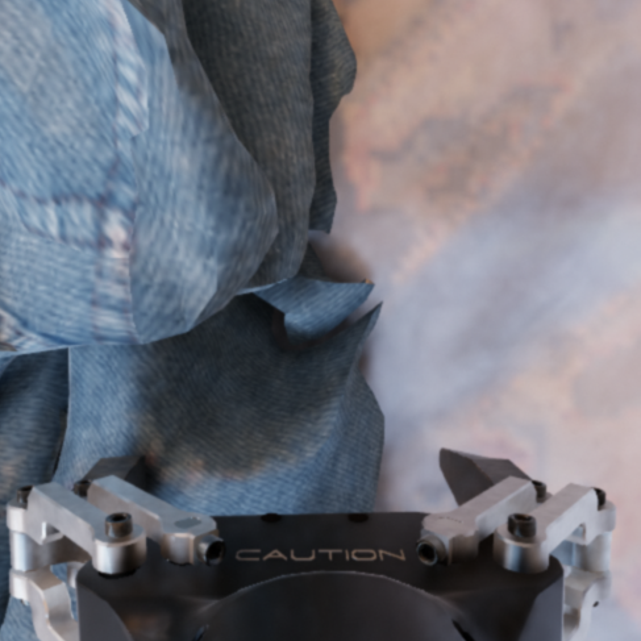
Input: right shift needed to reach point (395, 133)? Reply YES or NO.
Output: YES
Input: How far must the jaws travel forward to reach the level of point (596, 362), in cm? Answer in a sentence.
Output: Looking down the gripper's axis, the fingertips are behind point (596, 362) by 2.9 centimetres.
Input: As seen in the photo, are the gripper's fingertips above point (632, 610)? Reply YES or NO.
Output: YES.
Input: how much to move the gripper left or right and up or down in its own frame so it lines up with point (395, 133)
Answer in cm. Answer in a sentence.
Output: The in-plane displacement from the gripper axis to point (395, 133) amounts to 3.6 centimetres to the right and 11.9 centimetres up.
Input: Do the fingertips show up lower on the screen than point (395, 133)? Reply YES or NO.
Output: YES.
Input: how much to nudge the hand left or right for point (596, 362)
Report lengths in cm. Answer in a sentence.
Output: The lateral offset of point (596, 362) from the gripper fingertips is 12.7 centimetres to the right.
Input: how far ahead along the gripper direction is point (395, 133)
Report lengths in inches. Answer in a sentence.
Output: Only counting the approach direction, point (395, 133) is forward of the fingertip plane by 0.5 inches.
